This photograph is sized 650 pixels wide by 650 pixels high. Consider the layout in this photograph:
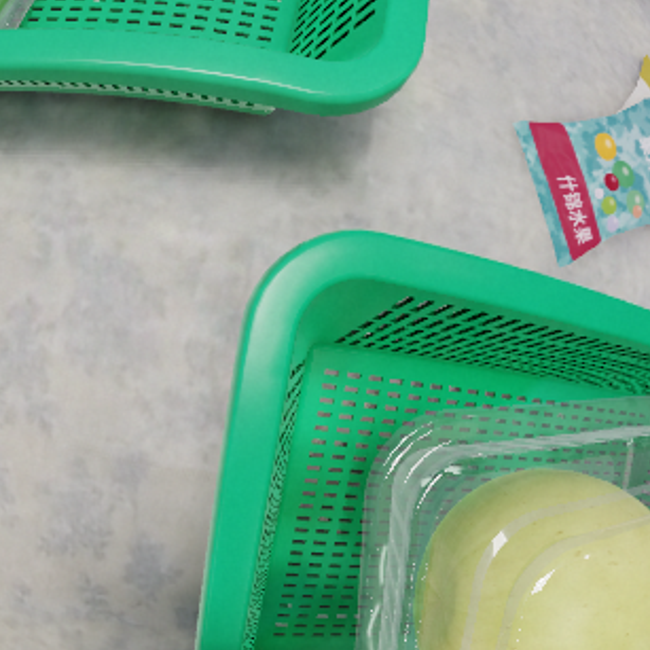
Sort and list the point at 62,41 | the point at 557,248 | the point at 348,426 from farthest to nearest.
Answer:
1. the point at 557,248
2. the point at 348,426
3. the point at 62,41

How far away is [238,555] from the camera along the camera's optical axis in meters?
0.138

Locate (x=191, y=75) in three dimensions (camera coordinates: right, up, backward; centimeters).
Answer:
(-3.8, 7.6, -13.1)

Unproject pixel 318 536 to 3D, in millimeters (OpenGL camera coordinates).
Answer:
(-2, -112, -241)

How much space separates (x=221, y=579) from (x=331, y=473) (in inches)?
4.33

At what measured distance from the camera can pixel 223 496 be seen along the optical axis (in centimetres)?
13.7

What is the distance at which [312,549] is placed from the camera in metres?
0.241

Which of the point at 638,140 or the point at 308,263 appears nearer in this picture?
the point at 308,263

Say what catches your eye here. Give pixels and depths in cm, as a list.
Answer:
- colorful snack packet (621, 157): 27.3 cm
- green plastic bin (320, 17): 19.3 cm

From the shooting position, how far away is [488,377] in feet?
0.850

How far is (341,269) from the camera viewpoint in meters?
0.142

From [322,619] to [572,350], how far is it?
19.9 cm

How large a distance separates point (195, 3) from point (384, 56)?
139mm

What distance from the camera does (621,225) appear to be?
277 millimetres

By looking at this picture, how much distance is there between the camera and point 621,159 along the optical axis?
27.3 centimetres

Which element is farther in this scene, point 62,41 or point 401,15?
point 401,15

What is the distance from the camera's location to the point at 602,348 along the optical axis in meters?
0.188

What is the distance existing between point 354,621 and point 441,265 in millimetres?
217
